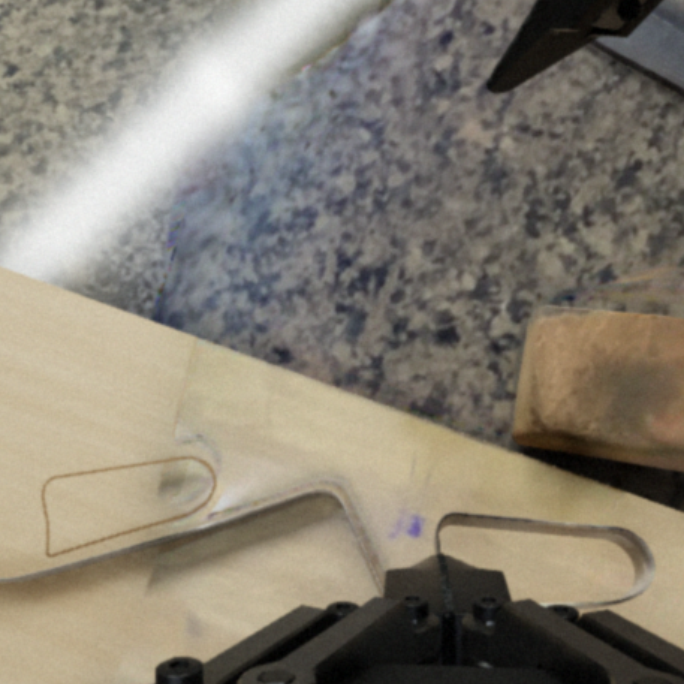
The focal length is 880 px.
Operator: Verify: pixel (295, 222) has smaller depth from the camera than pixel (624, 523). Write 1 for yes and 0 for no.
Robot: 0
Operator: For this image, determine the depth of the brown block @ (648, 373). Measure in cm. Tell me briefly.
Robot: About 26.9 cm.
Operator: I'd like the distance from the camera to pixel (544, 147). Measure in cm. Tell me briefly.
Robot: 33.3 cm from the camera.
